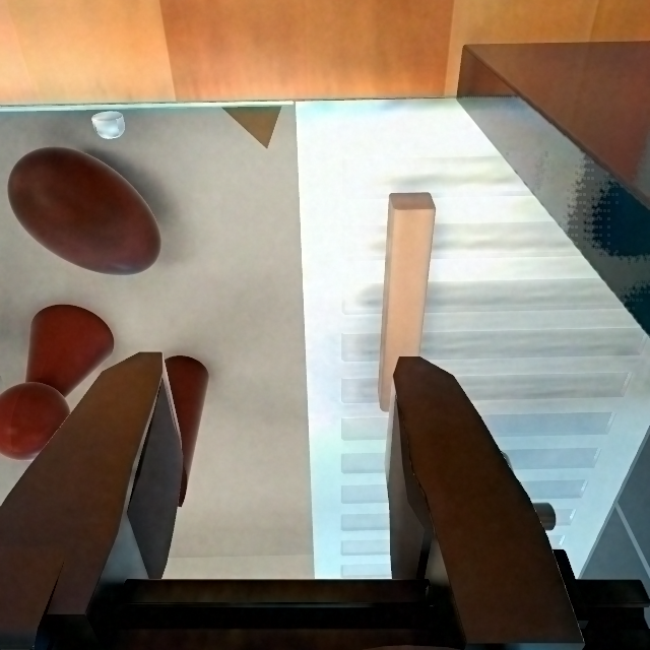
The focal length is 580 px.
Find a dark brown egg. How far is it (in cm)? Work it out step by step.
Location: (73, 195)
Edges: (57, 255), (114, 169)
Size in the image = sqrt((114 - 57)^2 + (255 - 169)^2) = 103 px
Physical size ≈ 3.9 cm
Distance from the camera = focal length * physical size / size in the image = 580 * 3.9 / 103 = 22.0 cm
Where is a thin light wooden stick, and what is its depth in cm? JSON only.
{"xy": [403, 213], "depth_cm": 13.7}
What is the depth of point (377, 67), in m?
0.127
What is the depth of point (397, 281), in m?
0.148
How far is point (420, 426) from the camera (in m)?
0.087
